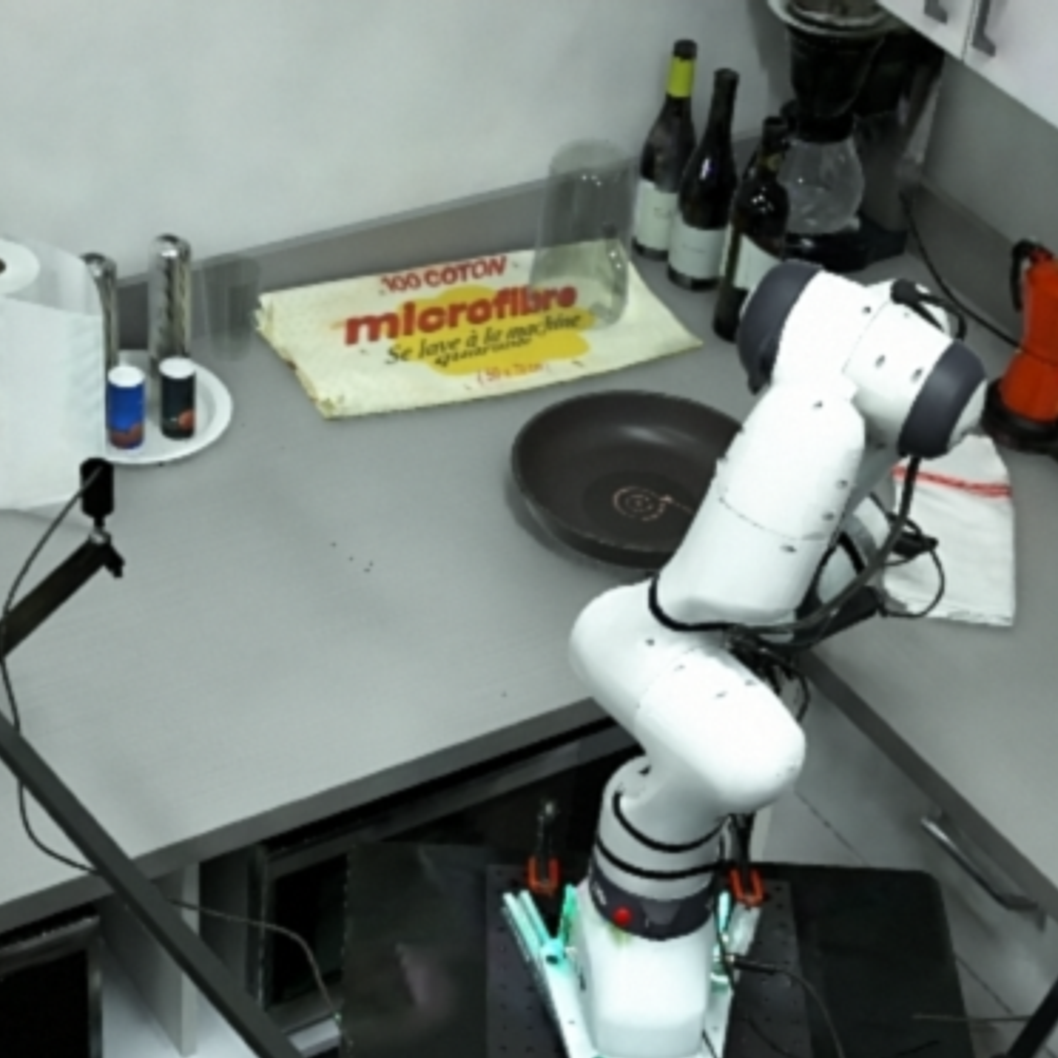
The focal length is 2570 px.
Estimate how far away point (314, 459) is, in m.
3.003
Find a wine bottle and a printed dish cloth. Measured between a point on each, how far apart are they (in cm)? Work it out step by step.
Wine bottle: pixel (715, 157), depth ~ 325.1 cm
Printed dish cloth: pixel (359, 362), depth ~ 315.1 cm
Difference across the image ~ 52.0 cm
Depth difference = 325.1 - 315.1 = 10.0 cm
Distance = sqrt(difference across the image**2 + depth difference**2) = sqrt(52.0**2 + 10.0**2) = 53.0 cm
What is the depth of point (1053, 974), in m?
2.677
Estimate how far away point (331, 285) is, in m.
3.223
